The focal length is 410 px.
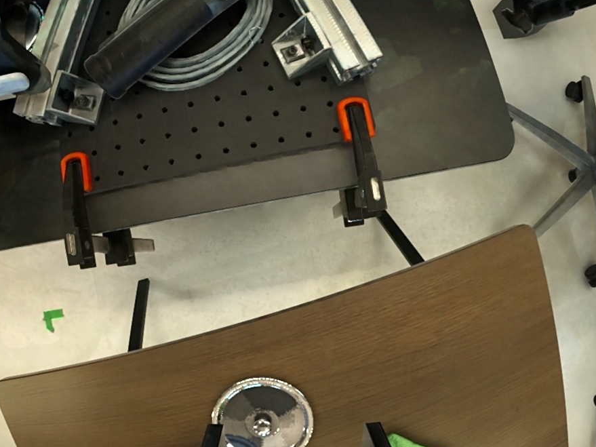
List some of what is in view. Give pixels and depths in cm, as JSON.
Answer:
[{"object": "black cylinder", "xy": [172, 25], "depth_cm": 30.7}, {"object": "silver pot lid", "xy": [273, 435], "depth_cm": 36.3}]

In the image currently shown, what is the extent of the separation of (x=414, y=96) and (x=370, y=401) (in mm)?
301

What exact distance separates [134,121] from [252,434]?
32.1 centimetres

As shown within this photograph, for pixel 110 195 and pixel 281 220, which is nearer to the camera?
pixel 110 195

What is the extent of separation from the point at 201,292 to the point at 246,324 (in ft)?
2.400

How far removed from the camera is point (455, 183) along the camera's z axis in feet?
3.653

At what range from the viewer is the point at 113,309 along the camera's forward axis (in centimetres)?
104.8

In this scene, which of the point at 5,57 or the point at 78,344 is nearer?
the point at 5,57

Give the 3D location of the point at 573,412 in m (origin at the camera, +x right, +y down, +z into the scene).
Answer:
(0.963, 0.664, 1.101)

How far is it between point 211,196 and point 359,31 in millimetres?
199

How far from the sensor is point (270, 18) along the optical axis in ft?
1.190

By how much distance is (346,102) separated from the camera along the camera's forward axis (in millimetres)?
353

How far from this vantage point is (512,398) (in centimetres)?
37.9

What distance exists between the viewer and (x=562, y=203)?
98.4 centimetres

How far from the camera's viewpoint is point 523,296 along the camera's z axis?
0.384 m

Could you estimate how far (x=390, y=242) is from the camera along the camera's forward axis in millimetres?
1095

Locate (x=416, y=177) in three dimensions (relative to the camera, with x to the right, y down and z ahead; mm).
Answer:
(333, -127, 1108)

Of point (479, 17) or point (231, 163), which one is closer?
point (231, 163)
